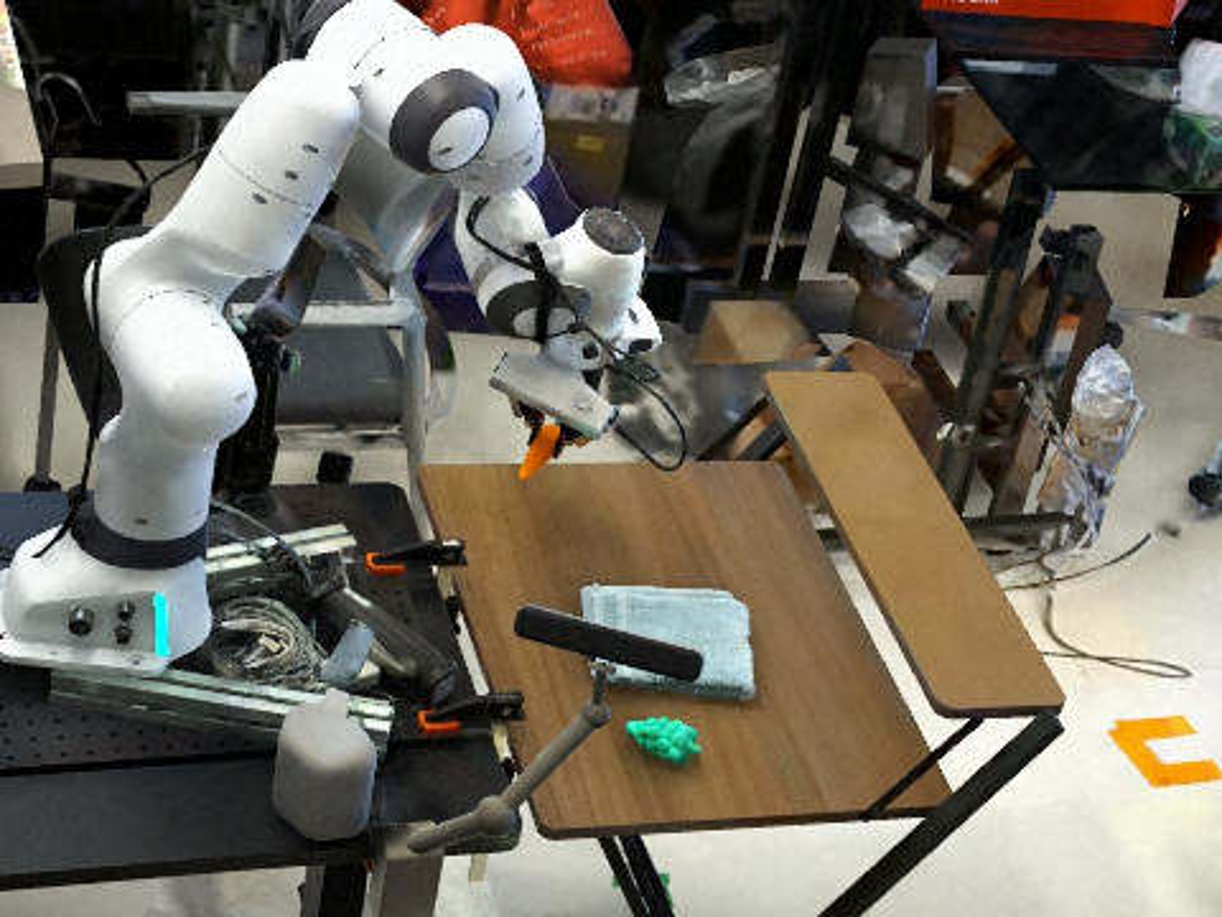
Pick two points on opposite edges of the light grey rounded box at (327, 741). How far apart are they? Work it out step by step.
Actual size ≈ 19.2 cm
Edges: (317, 840), (339, 642)
Apparent size = √((339 − 317)² + (840 − 642)²) = 199 px
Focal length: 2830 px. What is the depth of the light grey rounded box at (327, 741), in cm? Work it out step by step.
Depth = focal length × actual size / apparent size = 2830 × 19.2 / 199 = 273.0 cm
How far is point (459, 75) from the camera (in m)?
2.584
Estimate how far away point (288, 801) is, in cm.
269.4
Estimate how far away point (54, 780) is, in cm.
270.4
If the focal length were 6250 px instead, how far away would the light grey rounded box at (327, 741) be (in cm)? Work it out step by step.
Depth = focal length × actual size / apparent size = 6250 × 19.2 / 199 = 603.0 cm
